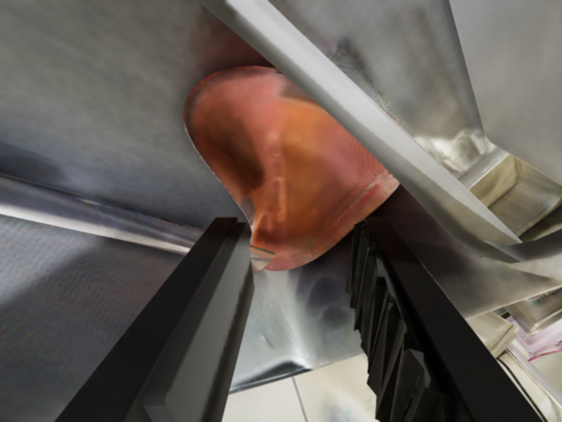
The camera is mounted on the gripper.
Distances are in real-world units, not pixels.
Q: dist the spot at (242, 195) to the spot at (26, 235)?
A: 0.093 m
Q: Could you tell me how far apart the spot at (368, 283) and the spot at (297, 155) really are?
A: 0.086 m
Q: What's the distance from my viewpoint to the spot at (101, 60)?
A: 0.083 m
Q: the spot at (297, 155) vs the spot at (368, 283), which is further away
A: The spot at (297, 155)
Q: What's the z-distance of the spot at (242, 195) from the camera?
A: 0.120 m
